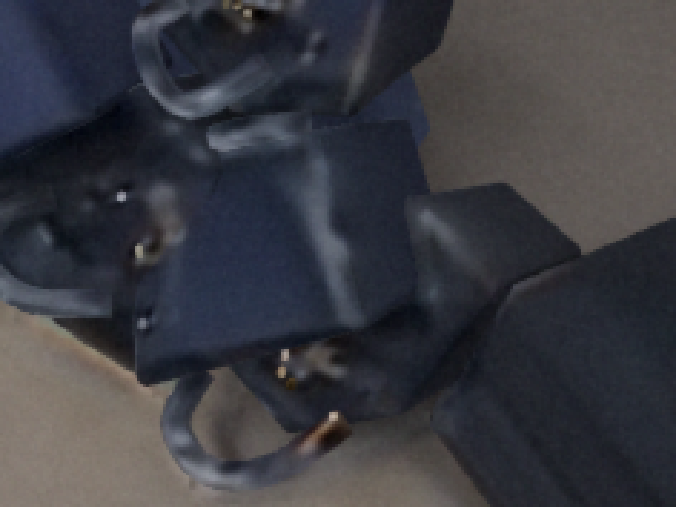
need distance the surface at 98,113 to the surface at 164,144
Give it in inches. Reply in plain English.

My estimate is 2.0 inches.

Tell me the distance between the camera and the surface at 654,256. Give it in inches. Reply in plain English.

It's 36.2 inches away.

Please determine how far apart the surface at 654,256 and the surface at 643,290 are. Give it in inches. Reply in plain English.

About 1.3 inches, straight-line.

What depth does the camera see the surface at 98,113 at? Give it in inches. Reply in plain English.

It's 36.0 inches away.

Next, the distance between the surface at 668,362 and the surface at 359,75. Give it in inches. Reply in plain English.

About 11.2 inches apart.

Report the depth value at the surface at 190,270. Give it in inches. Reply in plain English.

35.2 inches, roughly.

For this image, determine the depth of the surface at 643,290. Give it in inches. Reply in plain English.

That's 35.4 inches.

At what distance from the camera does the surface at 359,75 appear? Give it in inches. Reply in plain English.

It's 36.5 inches away.

